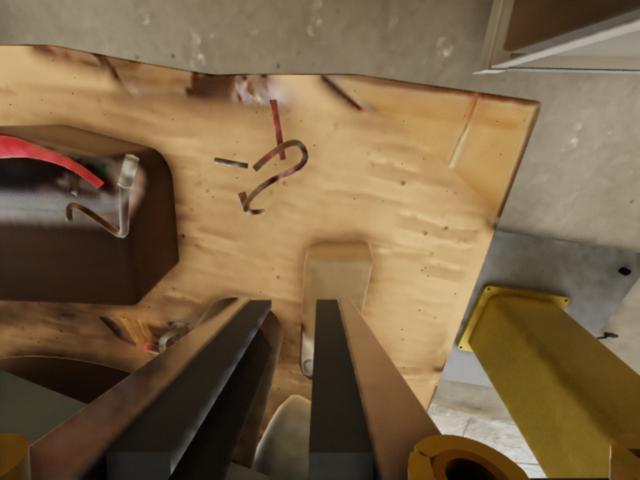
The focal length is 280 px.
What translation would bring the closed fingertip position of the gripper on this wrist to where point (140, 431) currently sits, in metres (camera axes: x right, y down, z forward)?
(-0.014, -0.007, -0.062)

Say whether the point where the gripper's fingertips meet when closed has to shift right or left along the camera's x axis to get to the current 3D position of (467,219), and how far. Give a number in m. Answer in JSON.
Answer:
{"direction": "right", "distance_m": 0.086}

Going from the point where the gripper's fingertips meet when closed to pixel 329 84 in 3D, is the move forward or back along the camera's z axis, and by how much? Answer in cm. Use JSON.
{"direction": "forward", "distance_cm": 2.4}

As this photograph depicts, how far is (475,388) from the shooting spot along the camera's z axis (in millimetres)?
804

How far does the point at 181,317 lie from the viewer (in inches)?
7.11

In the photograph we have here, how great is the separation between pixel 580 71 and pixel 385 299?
0.555 meters

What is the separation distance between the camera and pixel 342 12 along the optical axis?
46.2cm

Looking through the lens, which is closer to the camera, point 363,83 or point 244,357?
point 244,357

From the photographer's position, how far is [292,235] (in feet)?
0.499

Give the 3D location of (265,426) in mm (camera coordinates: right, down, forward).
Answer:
(-44, 151, 222)

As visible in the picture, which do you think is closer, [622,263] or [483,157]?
[483,157]

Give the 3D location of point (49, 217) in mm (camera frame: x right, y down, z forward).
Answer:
(-109, -9, 111)

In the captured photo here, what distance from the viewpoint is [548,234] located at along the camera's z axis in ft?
1.973

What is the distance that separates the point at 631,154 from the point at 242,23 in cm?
76.1

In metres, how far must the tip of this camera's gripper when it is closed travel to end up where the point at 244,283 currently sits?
0.078

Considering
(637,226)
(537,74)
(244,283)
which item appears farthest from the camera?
(637,226)

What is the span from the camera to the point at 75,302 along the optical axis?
0.128m

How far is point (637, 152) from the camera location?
525 millimetres

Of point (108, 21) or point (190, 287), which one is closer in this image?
point (190, 287)

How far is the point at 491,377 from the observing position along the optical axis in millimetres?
584

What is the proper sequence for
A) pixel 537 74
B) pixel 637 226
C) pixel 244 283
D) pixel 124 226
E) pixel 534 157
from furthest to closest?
pixel 637 226, pixel 534 157, pixel 537 74, pixel 244 283, pixel 124 226

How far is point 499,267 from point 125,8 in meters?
0.878

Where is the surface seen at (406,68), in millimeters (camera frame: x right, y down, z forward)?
(153, -305, 490)

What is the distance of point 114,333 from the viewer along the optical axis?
19.0 centimetres

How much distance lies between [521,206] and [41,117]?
715mm

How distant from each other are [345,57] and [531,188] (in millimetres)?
451

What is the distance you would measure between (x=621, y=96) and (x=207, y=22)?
0.740 metres
